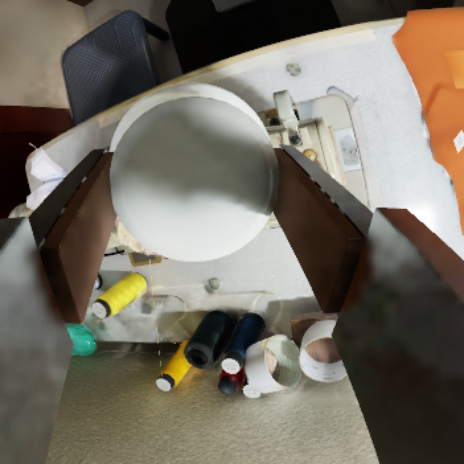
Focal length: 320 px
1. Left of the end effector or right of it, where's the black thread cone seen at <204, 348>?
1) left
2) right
2)
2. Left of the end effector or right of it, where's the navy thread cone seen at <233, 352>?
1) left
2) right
2)
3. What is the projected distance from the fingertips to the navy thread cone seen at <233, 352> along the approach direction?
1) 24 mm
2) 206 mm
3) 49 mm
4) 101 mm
2)
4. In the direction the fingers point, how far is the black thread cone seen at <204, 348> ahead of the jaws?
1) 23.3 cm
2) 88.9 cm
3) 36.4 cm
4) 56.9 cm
1)
